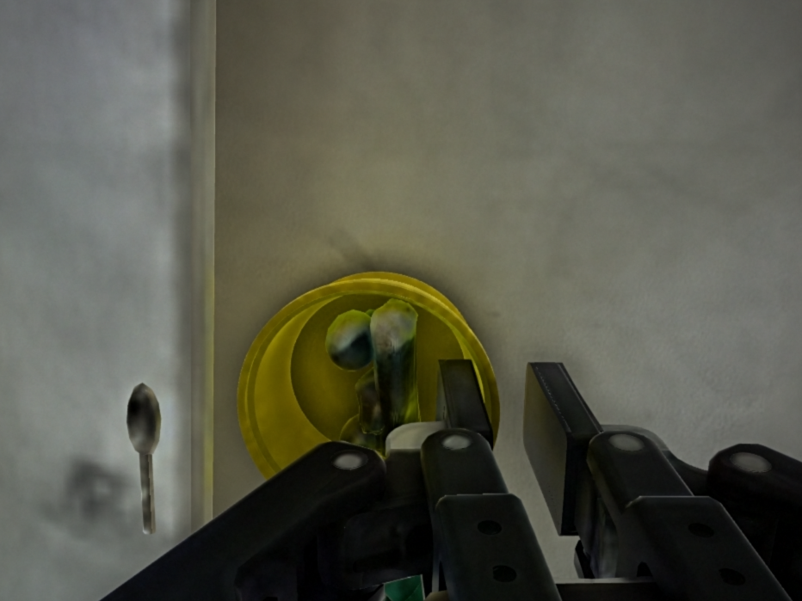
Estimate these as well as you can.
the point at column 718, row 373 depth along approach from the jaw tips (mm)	23
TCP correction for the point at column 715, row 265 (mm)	right: 58 and up: 27
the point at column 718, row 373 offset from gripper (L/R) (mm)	right: 62
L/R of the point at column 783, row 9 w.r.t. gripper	right
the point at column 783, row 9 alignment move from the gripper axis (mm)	right: 66 and up: 86
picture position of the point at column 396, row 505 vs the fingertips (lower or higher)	lower
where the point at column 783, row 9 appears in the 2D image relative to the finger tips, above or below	above
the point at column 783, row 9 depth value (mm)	169
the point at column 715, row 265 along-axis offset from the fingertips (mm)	25
